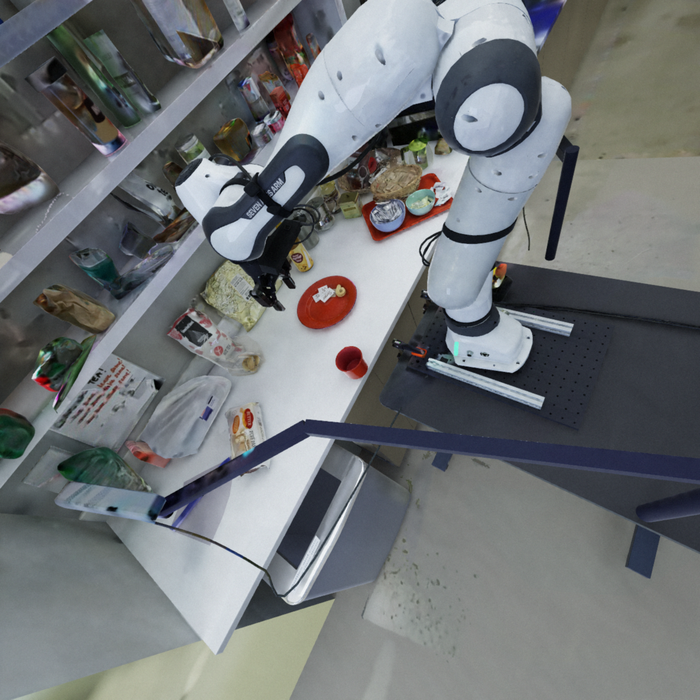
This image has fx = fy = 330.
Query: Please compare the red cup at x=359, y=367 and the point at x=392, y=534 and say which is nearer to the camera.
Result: The red cup at x=359, y=367.
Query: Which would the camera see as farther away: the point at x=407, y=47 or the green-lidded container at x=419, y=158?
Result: The green-lidded container at x=419, y=158.
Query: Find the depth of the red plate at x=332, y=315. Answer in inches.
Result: 50 inches.
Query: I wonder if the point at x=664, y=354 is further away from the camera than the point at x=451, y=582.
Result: No.
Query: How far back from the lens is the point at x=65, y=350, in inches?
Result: 31 inches.
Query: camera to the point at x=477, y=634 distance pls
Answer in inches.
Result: 53 inches.
